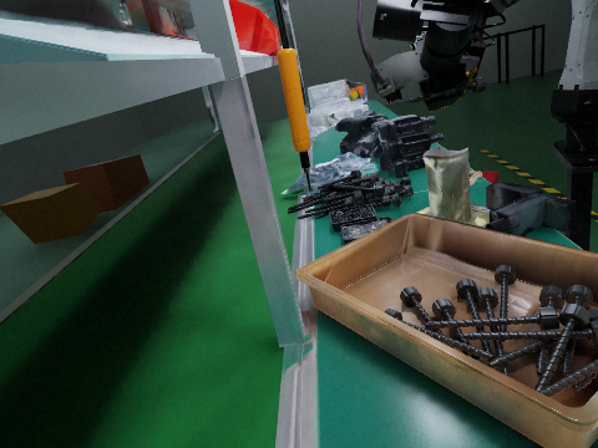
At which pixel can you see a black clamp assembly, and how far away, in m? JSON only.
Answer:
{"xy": [530, 210], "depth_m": 0.701}

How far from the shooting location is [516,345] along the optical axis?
0.483 meters

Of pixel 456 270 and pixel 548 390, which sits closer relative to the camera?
pixel 548 390

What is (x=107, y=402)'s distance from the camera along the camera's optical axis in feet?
1.750

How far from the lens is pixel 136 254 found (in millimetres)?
1009

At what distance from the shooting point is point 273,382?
51.0 centimetres

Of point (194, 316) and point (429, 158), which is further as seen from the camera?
point (429, 158)

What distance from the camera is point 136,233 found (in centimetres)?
116.3

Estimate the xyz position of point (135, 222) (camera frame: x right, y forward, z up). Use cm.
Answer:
(-49.4, 126.8, 0.6)

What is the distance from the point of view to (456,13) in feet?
1.775

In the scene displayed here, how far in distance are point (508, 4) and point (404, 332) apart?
2.223ft

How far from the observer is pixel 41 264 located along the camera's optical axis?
1071 mm

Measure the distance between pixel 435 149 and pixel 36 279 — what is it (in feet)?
3.037

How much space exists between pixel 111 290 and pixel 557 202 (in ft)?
2.706

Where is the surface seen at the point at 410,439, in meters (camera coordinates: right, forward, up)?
(0.104, 0.400, -0.201)

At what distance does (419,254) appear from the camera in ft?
2.360

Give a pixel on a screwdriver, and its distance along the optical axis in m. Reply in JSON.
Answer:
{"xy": [298, 111], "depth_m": 0.775}

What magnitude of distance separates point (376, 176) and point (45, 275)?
808mm

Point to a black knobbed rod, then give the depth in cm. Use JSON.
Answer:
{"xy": [581, 315], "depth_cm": 44.1}
